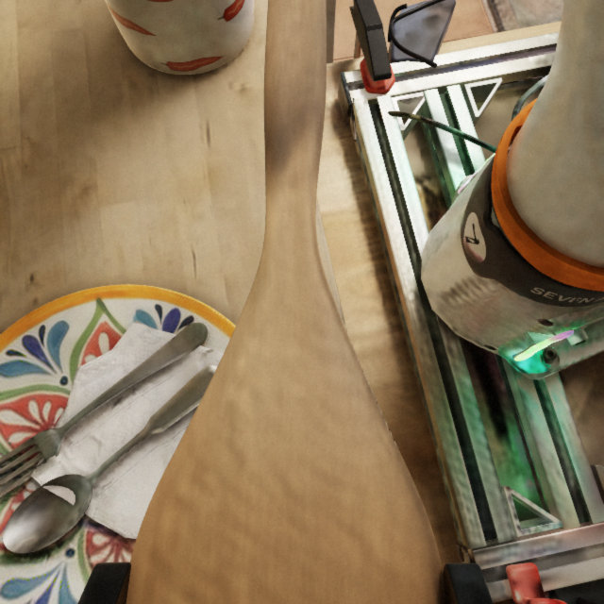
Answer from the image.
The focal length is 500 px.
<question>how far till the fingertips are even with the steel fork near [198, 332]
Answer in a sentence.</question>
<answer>Along where the gripper points, the separation between its tips and the steel fork is 10.7 inches.</answer>
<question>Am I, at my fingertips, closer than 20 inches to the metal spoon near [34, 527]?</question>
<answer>yes</answer>
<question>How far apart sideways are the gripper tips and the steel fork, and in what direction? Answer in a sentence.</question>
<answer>Centering the tool tip on the steel fork calls for a sideways translation of 3.1 inches to the left.</answer>
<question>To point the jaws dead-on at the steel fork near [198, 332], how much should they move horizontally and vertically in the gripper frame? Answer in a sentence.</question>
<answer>To line the gripper up with the steel fork near [198, 332] in its own frame, it should move 3.1 inches to the left and 3.5 inches down.</answer>
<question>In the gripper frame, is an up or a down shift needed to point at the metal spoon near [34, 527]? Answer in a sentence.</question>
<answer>In the gripper's own frame, pointing straight at the metal spoon near [34, 527] requires the gripper to move down.</answer>
